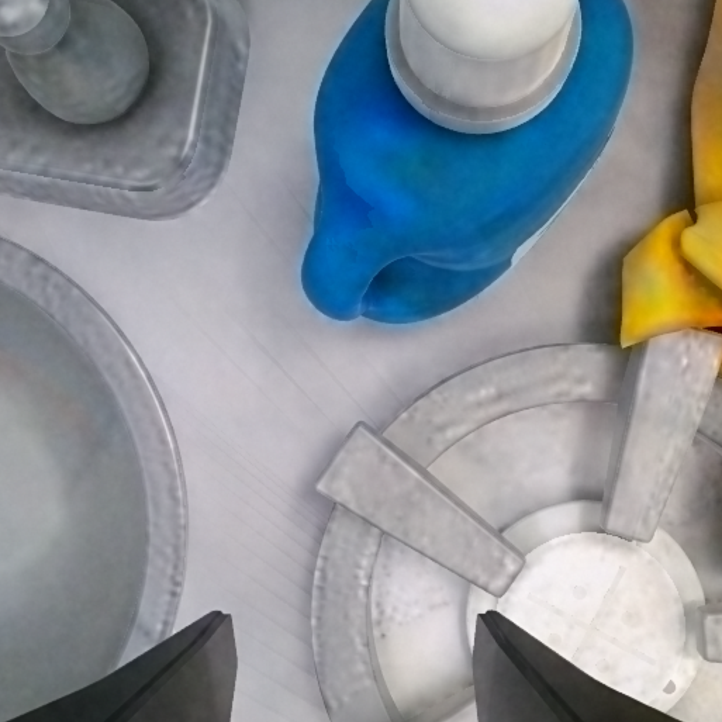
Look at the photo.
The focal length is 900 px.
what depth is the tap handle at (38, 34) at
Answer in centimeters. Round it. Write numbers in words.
Seventeen centimetres.
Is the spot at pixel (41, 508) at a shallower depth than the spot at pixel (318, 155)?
No.
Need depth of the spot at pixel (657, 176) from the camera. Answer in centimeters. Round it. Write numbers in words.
Twenty-two centimetres.
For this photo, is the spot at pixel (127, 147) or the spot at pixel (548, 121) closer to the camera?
The spot at pixel (548, 121).
